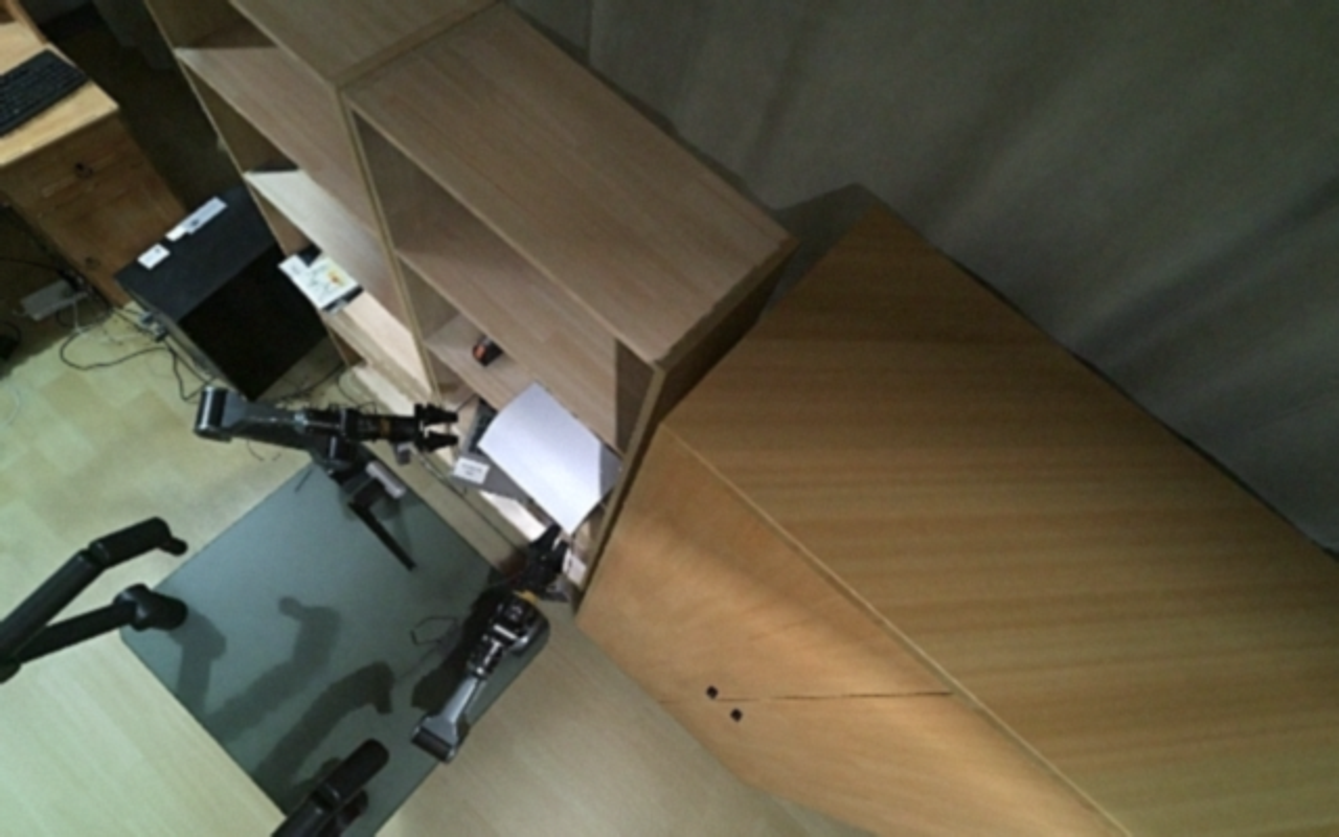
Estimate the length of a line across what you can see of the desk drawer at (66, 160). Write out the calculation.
Physical span ≈ 16.7 cm
Edges: (58, 143), (82, 192)
Span in the image = sqrt((82 - 58)^2 + (192 - 143)^2) = 55 px
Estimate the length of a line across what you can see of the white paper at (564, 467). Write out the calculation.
Physical span ≈ 29.2 cm
Edges: (504, 409), (598, 500)
Span in the image = sqrt((598 - 504)^2 + (500 - 409)^2) = 131 px
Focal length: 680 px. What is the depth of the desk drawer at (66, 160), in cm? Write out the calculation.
Depth = focal length * physical span / span in the image = 680 * 16.7 / 55 = 206.5 cm
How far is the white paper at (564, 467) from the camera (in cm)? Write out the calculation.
Depth = focal length * physical span / span in the image = 680 * 29.2 / 131 = 151.6 cm
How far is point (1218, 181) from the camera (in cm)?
67.3
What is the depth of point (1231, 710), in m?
0.703
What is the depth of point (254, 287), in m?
2.174
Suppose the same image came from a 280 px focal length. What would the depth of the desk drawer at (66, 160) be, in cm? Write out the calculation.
Depth = focal length * physical span / span in the image = 280 * 16.7 / 55 = 85.0 cm
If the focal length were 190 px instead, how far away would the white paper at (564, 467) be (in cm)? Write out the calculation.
Depth = focal length * physical span / span in the image = 190 * 29.2 / 131 = 42.4 cm
